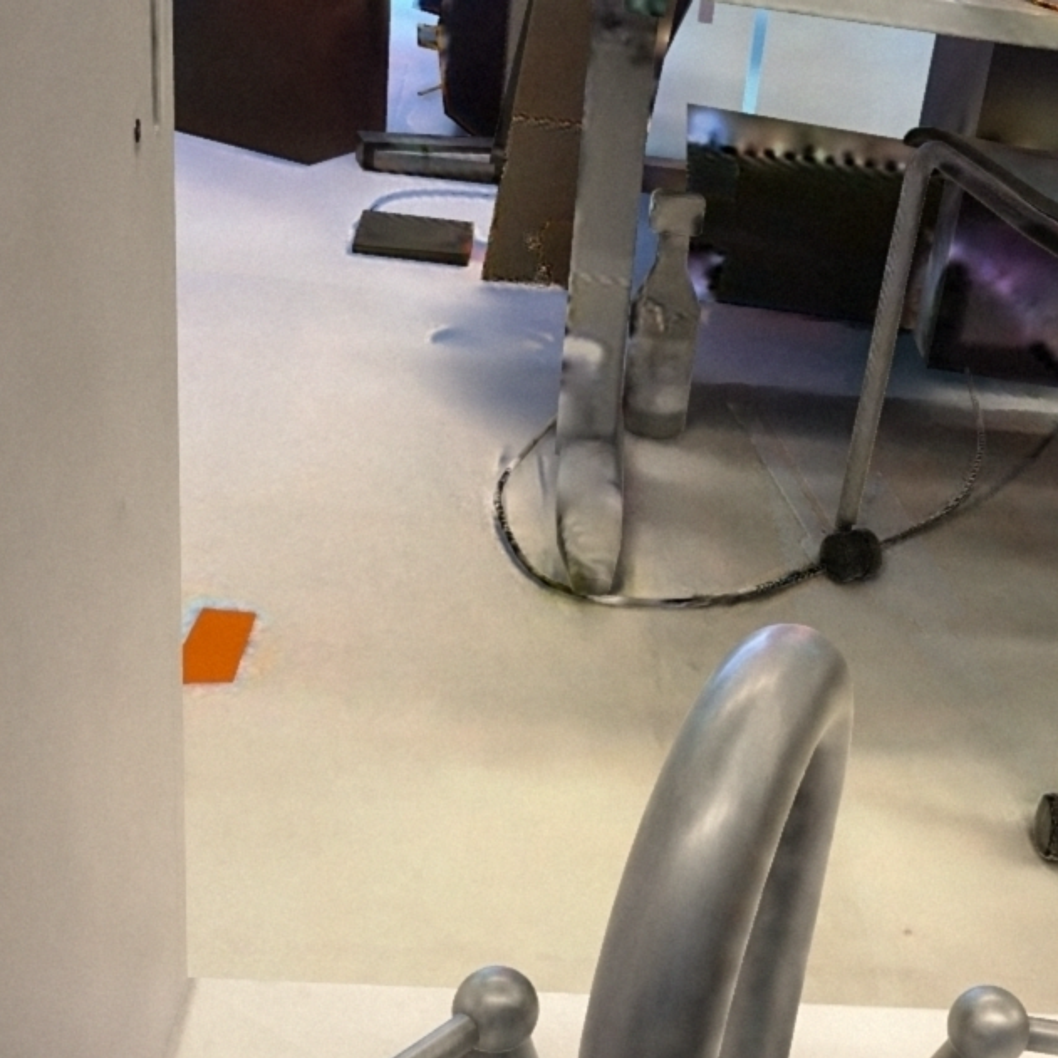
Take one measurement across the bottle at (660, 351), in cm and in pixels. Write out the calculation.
True size ≈ 28.4 cm
Opposite edges: (651, 439), (678, 191)
Size in pixels = sqrt((678 - 651)^2 + (439 - 191)^2) = 249 px
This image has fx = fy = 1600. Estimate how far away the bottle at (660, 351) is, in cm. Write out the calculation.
Distance = focal length * true size / size in pixels = 1600 * 28.4 / 249 = 182.5 cm
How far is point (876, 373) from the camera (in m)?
1.545
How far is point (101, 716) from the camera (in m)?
0.279
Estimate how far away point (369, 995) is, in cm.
39.5
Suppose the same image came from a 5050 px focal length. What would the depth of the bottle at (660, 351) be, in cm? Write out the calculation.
Distance = focal length * true size / size in pixels = 5050 * 28.4 / 249 = 576.0 cm
